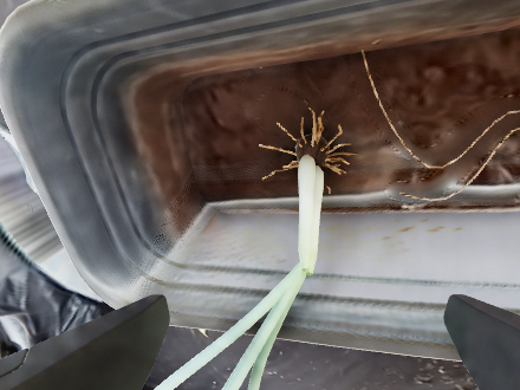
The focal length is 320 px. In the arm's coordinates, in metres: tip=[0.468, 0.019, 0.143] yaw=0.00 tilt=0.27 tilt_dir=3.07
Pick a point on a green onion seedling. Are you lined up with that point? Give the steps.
Green onion seedling: at (309, 188)
Spot straight below the gripper: (346, 193)
Offset right in the image ≈ -0.014 m
Offset up in the image ≈ 0.015 m
Image right, in the arm's axes = (cos(yaw), sin(yaw)) = (cos(0.00), sin(0.00)) = (1.000, 0.000)
Image up, in the arm's axes = (-sin(yaw), cos(yaw)) = (0.000, 1.000)
Move = offset right × image right + offset up × image up = -0.014 × (1.000, 0.000) + 0.015 × (0.000, 1.000) = (-0.014, 0.015) m
Goal = tip + move = (0.468, 0.019) + (-0.014, 0.015) = (0.454, 0.034) m
Distance to move = √((-0.014)² + 0.015²) = 0.021 m
Lined up (within 0.02 m)? 0.021 ≥ 0.02, so no
